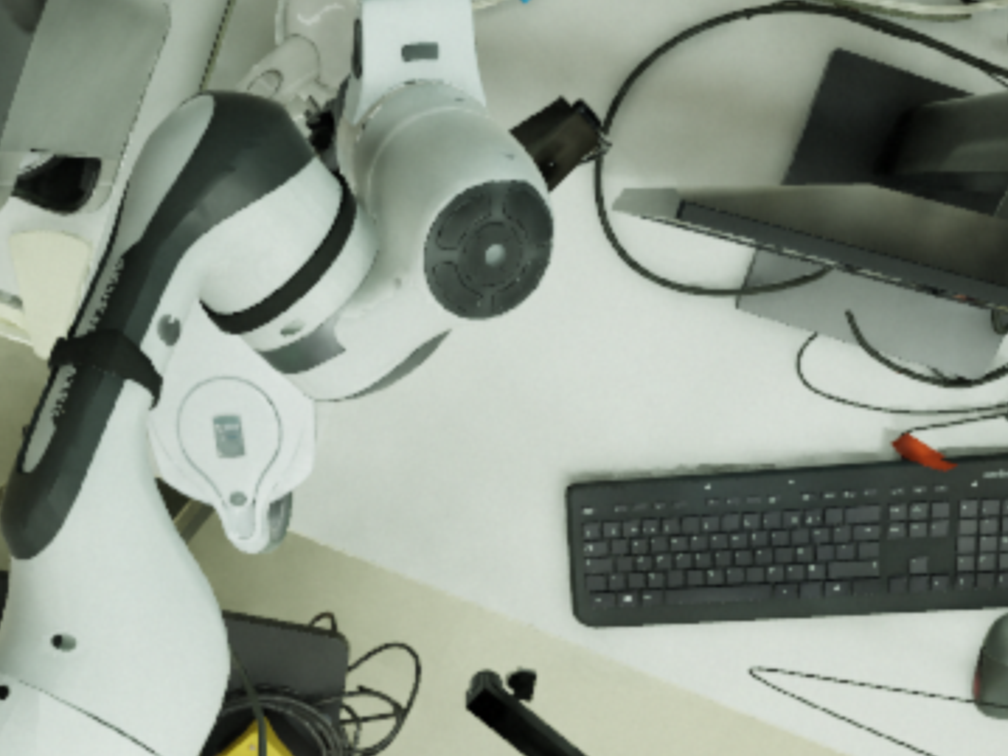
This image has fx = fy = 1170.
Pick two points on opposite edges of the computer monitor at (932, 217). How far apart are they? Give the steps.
Real size ≈ 25.0 cm
Edges: (925, 364), (939, 82)
Size in pixels = √((939 − 925)² + (364 − 82)²) = 282 px
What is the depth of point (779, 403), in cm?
111.9
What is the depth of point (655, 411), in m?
1.135
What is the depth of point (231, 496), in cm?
93.3
